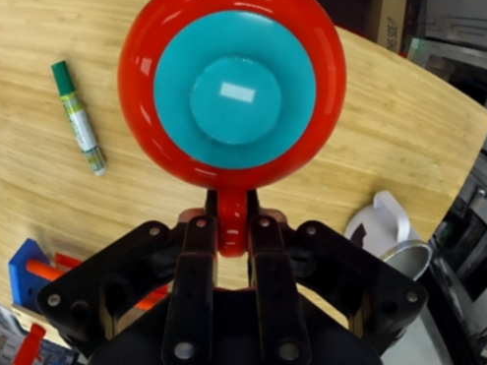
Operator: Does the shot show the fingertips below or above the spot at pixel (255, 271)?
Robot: above
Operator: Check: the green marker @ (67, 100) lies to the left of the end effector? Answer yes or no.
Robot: yes
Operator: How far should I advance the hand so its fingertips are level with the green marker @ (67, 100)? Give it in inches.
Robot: 4.7
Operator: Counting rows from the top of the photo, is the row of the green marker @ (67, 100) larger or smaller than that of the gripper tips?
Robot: smaller
